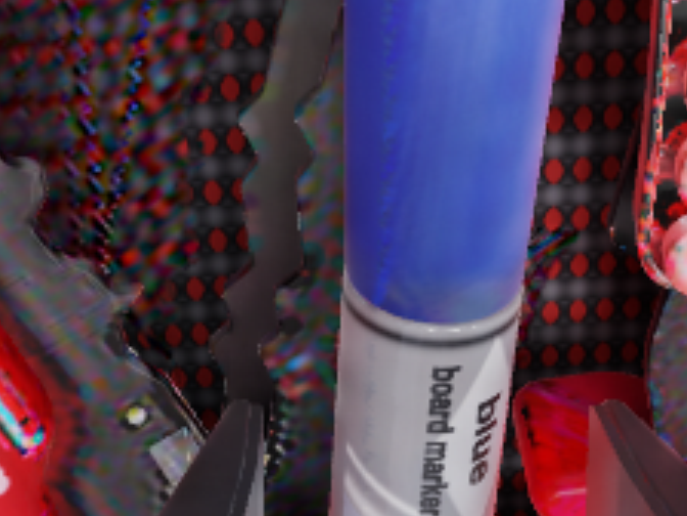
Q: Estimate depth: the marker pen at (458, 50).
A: 11.5 cm.
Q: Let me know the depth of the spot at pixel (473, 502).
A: 14.2 cm.
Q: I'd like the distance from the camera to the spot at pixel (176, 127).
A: 15.9 cm.
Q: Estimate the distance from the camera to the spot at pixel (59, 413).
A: 15.7 cm.
